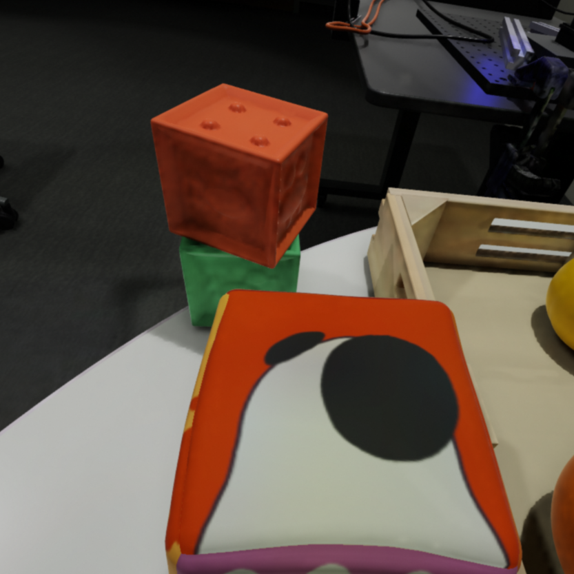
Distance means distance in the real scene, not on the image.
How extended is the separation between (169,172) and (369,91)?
1.128ft

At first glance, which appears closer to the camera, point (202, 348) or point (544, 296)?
point (202, 348)

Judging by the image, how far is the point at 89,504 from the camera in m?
0.16

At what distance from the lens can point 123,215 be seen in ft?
4.82

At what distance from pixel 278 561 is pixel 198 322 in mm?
146

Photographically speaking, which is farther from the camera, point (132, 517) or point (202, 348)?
point (202, 348)

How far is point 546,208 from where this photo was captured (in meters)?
0.23

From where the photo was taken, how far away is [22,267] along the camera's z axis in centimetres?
125.8

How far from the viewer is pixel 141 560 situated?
0.14m

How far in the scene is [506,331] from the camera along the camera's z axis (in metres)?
0.23

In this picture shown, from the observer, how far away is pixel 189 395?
0.622 feet

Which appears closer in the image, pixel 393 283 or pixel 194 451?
pixel 194 451

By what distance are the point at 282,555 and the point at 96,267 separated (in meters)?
1.34

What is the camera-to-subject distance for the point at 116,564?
0.14 metres

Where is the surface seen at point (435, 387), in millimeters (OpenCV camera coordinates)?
(40, 27, 106)

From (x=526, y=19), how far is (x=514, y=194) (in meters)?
0.79

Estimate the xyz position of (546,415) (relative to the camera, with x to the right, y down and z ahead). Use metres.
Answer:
(0.126, 0.062, 0.188)
